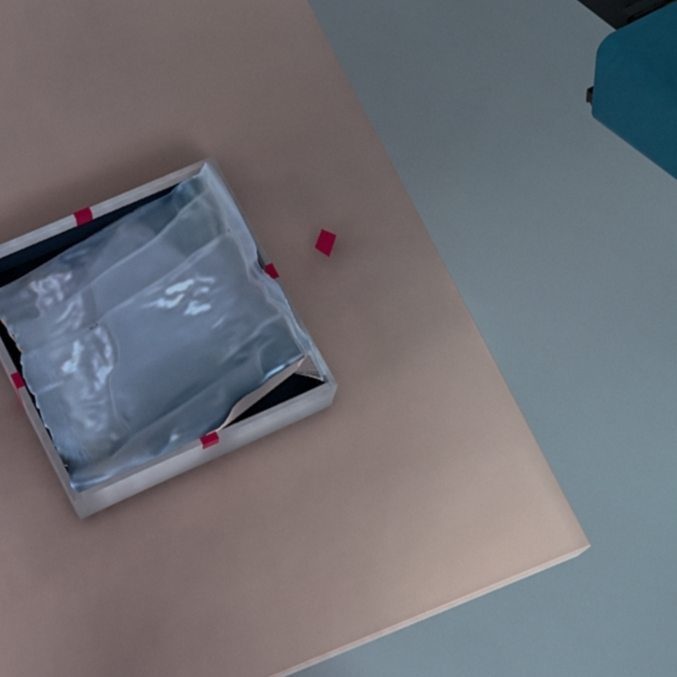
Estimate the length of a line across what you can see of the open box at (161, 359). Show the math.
Actual size ≈ 17.9 cm
Opposite edges: (91, 206), (208, 461)
Size in the image = √((208 - 91)² + (461 - 206)²) = 281 px
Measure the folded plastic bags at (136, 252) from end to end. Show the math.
Actual size ≈ 16.6 cm
Opposite edges: (7, 331), (231, 195)
Size in the image = √((231 - 7)² + (331 - 195)²) = 262 px
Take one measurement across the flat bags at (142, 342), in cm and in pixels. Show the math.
Actual size ≈ 16.3 cm
Opposite edges: (39, 409), (261, 267)
Size in the image = √((261 - 39)² + (409 - 267)²) = 264 px
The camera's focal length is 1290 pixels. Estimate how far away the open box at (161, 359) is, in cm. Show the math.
Distance from the camera = focal length · actual size / size in the image = 1290 · 17.9 / 281 = 82.2 cm
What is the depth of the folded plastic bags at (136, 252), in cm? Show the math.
Distance from the camera = focal length · actual size / size in the image = 1290 · 16.6 / 262 = 81.7 cm
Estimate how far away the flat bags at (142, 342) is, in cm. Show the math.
Distance from the camera = focal length · actual size / size in the image = 1290 · 16.3 / 264 = 79.6 cm
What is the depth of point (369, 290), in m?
0.860
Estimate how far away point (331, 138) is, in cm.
90.5
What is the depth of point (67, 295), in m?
0.817
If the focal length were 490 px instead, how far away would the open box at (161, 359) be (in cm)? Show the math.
Distance from the camera = focal length · actual size / size in the image = 490 · 17.9 / 281 = 31.2 cm
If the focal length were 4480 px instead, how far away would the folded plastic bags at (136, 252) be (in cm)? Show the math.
Distance from the camera = focal length · actual size / size in the image = 4480 · 16.6 / 262 = 283.8 cm
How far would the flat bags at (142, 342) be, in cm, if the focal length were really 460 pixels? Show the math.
Distance from the camera = focal length · actual size / size in the image = 460 · 16.3 / 264 = 28.4 cm
